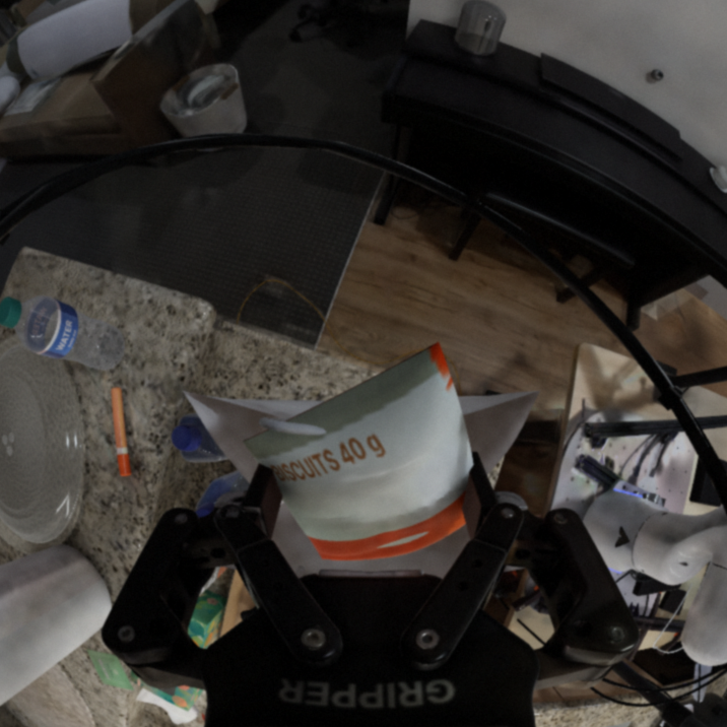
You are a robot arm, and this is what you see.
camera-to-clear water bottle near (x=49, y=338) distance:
28.4 cm
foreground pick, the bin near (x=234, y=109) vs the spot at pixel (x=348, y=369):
The spot at pixel (x=348, y=369)
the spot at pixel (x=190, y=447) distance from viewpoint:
35.3 cm
